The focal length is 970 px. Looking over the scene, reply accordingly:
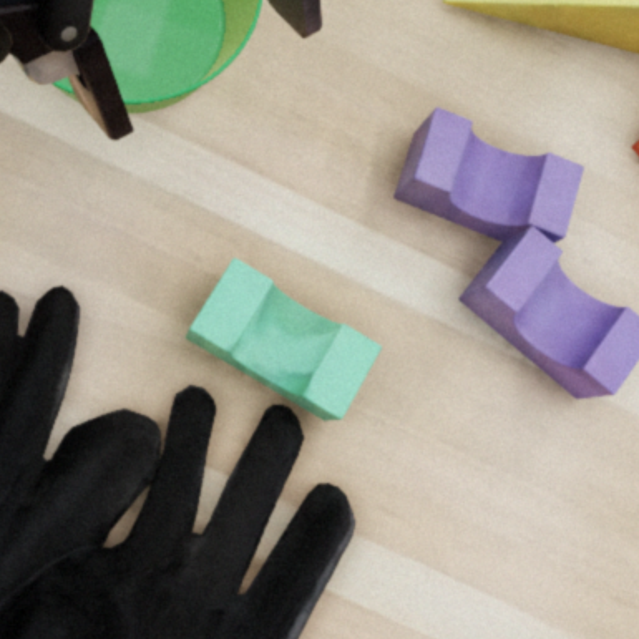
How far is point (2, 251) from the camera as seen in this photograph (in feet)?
1.416

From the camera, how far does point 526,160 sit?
0.454 meters

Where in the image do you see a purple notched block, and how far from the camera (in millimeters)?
(492, 175), 457 millimeters

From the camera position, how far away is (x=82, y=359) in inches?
17.01

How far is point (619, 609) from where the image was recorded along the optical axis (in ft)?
1.516

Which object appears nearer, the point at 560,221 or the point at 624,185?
the point at 560,221

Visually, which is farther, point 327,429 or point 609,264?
point 609,264

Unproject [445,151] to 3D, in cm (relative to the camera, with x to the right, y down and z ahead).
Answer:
(5.7, -7.6, 43.5)

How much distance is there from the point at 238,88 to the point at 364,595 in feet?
0.787

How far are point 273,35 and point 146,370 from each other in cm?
17.4

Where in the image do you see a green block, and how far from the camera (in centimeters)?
(332, 364), 41.3 centimeters

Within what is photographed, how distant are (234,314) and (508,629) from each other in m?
0.190

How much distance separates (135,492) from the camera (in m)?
0.422

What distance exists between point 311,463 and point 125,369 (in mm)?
93

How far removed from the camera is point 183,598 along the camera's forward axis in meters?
0.416

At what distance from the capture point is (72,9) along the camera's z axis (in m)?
0.215

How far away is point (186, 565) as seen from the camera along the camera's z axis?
0.420m

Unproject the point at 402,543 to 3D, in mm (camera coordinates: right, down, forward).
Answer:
(37, 100, 448)

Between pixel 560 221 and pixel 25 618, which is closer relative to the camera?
pixel 25 618
